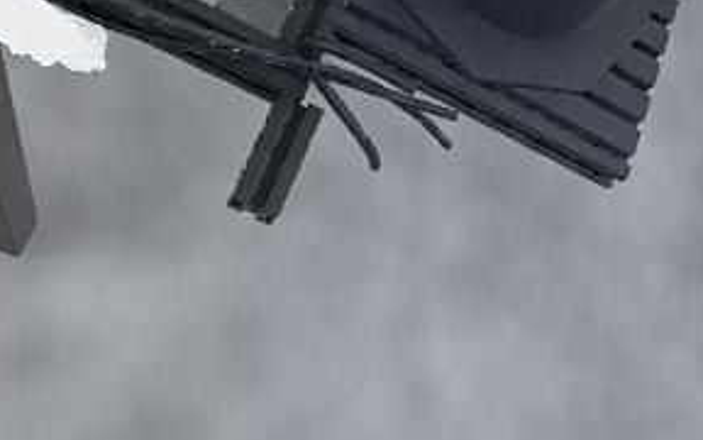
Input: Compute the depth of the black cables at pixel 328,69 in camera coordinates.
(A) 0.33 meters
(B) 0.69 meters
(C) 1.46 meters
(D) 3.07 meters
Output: A
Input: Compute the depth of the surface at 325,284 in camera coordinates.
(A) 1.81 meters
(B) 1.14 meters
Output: B
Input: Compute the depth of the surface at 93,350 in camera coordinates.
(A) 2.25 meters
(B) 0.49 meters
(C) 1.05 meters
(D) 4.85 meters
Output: C
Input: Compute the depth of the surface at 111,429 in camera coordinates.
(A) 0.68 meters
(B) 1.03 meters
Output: B
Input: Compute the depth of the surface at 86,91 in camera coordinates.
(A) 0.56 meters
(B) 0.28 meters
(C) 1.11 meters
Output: C
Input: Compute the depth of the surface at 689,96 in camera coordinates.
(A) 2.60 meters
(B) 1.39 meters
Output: B
